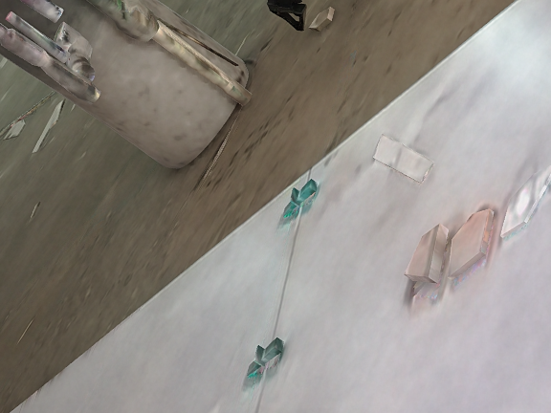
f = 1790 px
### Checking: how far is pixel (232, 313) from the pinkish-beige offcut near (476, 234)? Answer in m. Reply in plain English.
My estimate is 0.59 m.

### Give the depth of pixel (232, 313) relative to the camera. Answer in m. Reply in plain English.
2.52 m, roughly.

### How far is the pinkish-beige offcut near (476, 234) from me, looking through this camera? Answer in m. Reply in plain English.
2.02 m or so.

